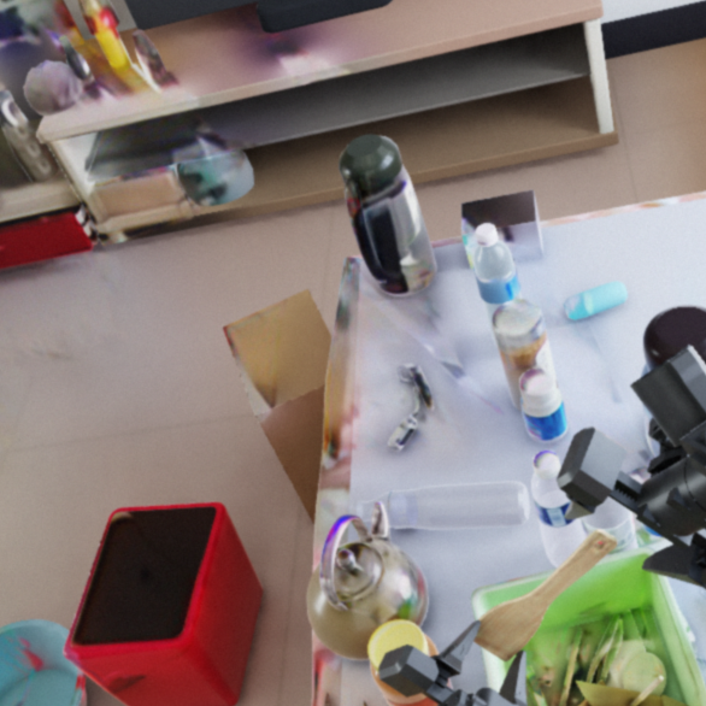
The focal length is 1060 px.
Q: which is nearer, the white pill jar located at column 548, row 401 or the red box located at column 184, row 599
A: The white pill jar.
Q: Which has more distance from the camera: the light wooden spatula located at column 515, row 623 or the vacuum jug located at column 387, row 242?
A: The vacuum jug.
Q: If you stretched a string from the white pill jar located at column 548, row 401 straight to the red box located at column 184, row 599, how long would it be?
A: Roughly 0.73 m.
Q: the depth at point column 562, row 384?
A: Roughly 1.66 m.
